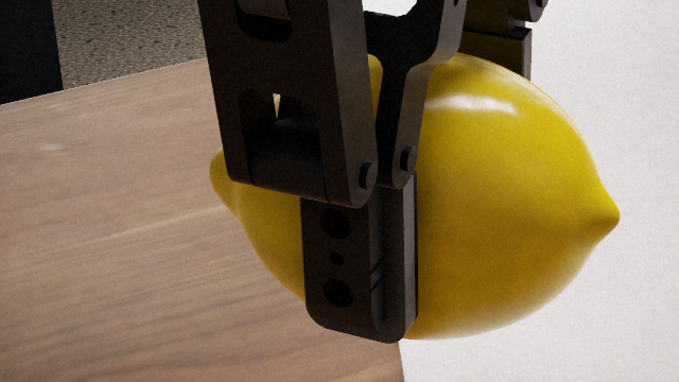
Question: From the camera's viewpoint, is the spot at (538,4) closer in than the spot at (203,210)? Reply YES or NO.
Answer: YES.

Question: If you measured from the camera, how much farther would the spot at (51,200) be than the spot at (305,201)? (in cm) Answer in a sentence.
Answer: That's about 25.8 centimeters.

Question: Tell me whether the spot at (450,39) is closer to the camera than the spot at (636,244). Reply YES or NO.
Answer: YES.

